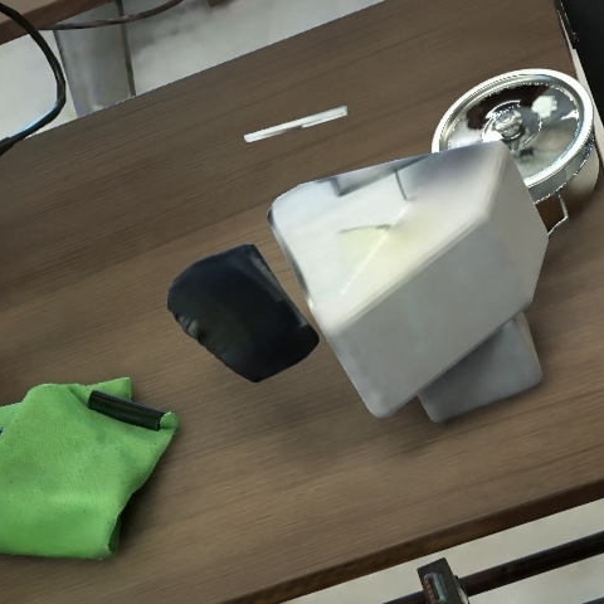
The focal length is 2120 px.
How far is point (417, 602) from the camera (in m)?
1.58
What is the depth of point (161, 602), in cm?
114.5
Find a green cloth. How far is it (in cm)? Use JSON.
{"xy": [49, 466], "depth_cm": 120.1}
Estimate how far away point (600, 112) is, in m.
1.39
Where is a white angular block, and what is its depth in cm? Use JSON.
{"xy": [389, 264], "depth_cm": 105.8}
